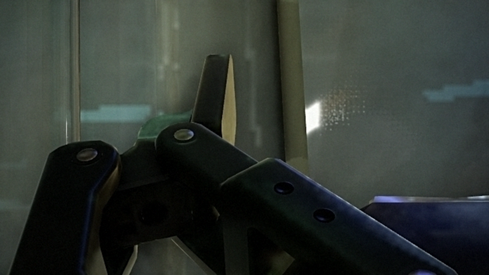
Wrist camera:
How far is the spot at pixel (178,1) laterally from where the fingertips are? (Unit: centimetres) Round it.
6cm left
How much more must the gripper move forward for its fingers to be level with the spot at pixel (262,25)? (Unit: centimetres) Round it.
2cm
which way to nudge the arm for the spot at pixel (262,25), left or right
left
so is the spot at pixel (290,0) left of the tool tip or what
yep
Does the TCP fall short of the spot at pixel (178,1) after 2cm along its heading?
nope
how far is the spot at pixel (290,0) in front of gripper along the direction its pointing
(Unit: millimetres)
14mm
